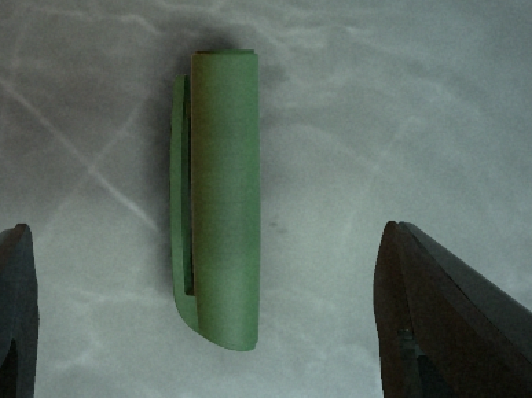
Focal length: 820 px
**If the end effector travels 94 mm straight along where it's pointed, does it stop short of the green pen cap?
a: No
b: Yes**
a

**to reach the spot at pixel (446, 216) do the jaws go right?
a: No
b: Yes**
b

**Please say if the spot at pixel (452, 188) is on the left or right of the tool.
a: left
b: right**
b

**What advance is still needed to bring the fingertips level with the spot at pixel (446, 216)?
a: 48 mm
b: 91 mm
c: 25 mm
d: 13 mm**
a

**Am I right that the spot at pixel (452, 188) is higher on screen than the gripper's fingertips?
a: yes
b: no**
a

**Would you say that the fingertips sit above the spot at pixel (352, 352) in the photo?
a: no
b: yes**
b

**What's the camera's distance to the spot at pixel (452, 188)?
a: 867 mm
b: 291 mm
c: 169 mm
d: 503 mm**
c

